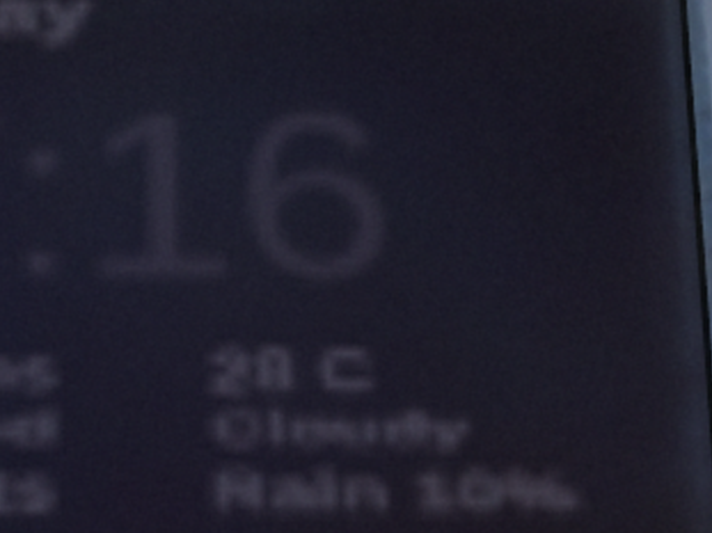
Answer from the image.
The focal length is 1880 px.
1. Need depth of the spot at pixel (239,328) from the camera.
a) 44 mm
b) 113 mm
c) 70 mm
b
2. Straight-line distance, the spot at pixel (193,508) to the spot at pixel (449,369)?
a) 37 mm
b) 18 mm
b
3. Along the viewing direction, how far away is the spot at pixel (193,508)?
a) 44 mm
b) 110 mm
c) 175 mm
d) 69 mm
b
